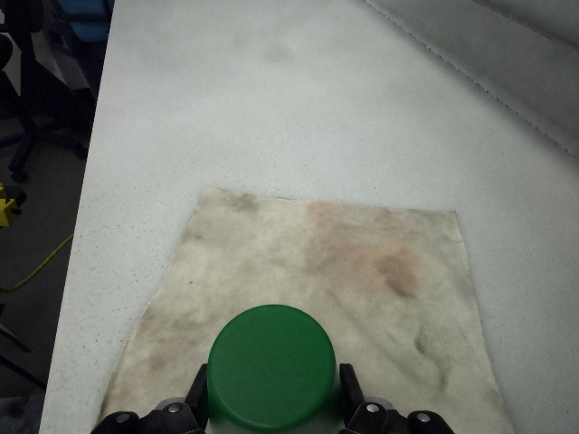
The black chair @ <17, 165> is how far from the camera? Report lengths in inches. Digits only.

67.2

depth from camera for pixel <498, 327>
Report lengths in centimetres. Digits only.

30.7

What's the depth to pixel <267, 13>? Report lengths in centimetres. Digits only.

85.4

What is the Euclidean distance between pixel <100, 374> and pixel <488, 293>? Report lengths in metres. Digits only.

0.334

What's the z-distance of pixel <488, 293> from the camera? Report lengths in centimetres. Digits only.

33.0

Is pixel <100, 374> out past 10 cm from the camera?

Yes.

